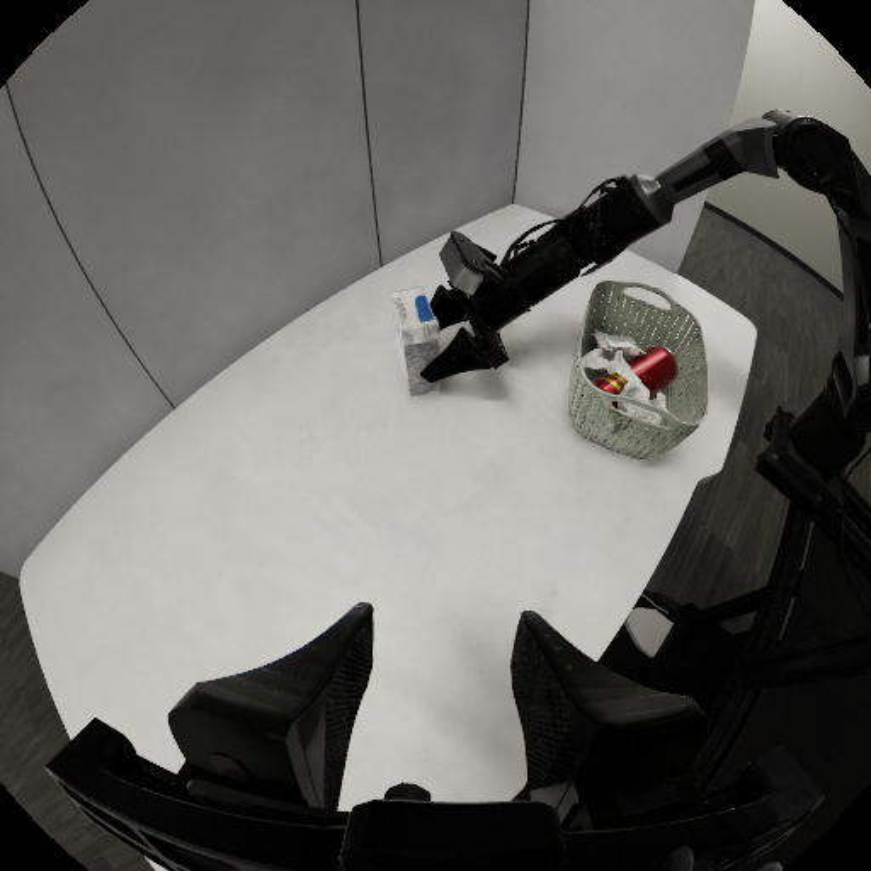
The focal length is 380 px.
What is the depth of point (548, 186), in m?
0.68
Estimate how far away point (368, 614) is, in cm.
10.2
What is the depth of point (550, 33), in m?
0.40
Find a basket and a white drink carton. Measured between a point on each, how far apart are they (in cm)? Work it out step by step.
Basket: at (625, 438), depth ~ 36.2 cm
White drink carton: at (414, 341), depth ~ 37.2 cm
Gap across the image ~ 23.7 cm
Depth gap = 37.2 - 36.2 = 1.0 cm
Total distance = sqrt(gap across the image**2 + depth gap**2) = sqrt(23.7**2 + 1.0**2) = 23.7 cm
